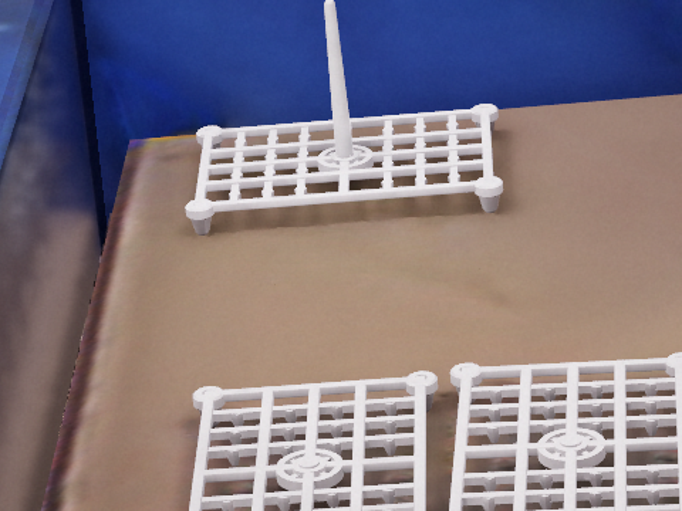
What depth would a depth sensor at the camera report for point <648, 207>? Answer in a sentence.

Point <648, 207> lies at roughly 99.9 centimeters from the camera.

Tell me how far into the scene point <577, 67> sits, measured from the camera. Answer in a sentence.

Measured from the camera, point <577, 67> is 109.1 centimeters away.

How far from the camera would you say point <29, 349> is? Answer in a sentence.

Seen from the camera, point <29, 349> lies at a depth of 94.3 centimeters.

